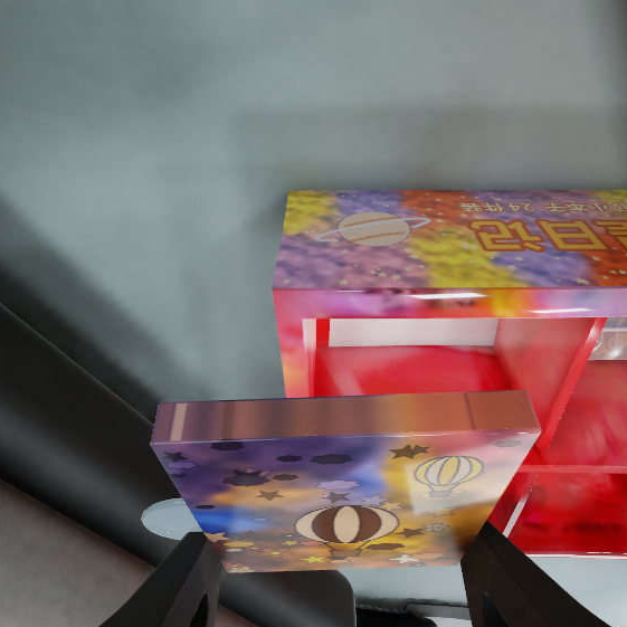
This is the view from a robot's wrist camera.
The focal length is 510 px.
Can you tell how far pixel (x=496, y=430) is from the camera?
The depth is 6.9cm.
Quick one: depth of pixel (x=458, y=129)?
It's about 25.4cm away.
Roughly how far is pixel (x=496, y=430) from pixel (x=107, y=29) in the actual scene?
The distance is about 24.1cm.
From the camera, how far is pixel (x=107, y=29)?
Depth: 22.6cm.
